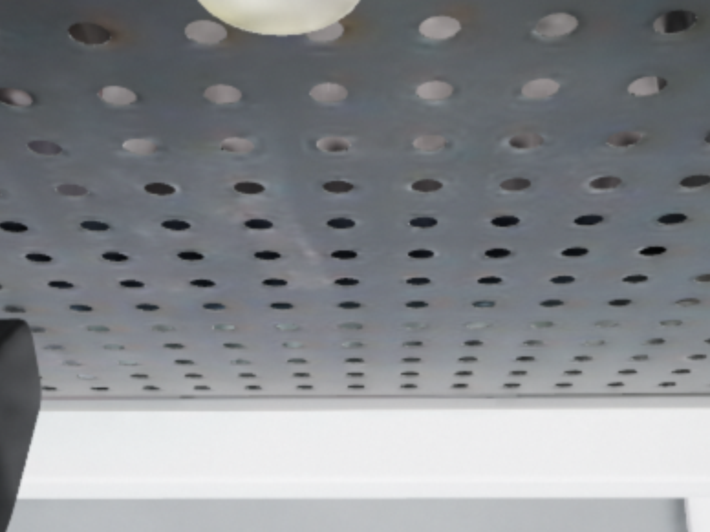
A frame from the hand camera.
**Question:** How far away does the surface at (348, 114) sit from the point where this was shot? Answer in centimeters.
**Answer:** 16.1 cm.

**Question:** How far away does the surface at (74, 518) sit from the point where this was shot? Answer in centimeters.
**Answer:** 117.5 cm.

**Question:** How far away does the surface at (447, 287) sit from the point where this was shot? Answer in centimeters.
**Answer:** 23.3 cm.

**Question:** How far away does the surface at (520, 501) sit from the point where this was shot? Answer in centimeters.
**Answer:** 116.9 cm.

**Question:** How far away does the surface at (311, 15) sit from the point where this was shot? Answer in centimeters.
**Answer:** 7.1 cm.

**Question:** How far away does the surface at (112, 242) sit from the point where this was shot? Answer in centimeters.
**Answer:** 20.8 cm.

